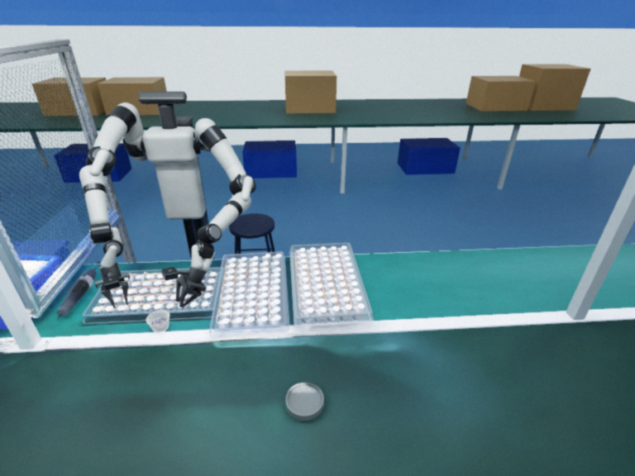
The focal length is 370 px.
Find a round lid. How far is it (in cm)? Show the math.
Position in the image: (304, 408)
Edge pixels: (285, 401), (323, 401)
Size in pixels = 323 - 285 = 38 px
Real size ≈ 10.2 cm
Distance from the camera = focal length * real size / size in pixels = 370 * 10.2 / 38 = 99.3 cm
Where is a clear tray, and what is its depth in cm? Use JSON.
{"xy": [314, 319], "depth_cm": 119.4}
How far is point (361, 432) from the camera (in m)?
0.938
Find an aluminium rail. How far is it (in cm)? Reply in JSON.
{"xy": [555, 316], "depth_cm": 129.5}
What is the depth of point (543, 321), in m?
1.271
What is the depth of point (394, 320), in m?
1.272
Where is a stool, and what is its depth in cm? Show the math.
Position in the image: (248, 228)
Edge pixels: (232, 234), (272, 232)
Size in pixels = sqrt((272 - 232)^2 + (234 - 232)^2) = 40 px
Real size ≈ 25.2 cm
Distance from the camera = focal length * real size / size in pixels = 370 * 25.2 / 40 = 233.1 cm
